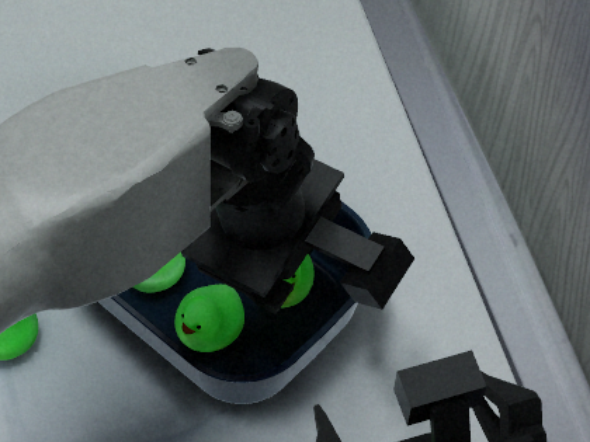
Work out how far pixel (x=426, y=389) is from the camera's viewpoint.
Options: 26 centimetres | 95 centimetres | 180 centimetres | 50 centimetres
95 centimetres
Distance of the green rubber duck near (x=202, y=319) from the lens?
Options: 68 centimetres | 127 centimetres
127 centimetres
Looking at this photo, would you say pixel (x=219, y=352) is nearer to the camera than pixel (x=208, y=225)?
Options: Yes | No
No
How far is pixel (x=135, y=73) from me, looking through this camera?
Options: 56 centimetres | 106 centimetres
106 centimetres
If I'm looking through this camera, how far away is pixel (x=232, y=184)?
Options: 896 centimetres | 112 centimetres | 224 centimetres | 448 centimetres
112 centimetres
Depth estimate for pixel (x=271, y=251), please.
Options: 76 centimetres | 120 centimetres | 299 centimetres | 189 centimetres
120 centimetres
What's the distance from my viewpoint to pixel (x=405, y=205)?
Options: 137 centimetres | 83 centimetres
137 centimetres
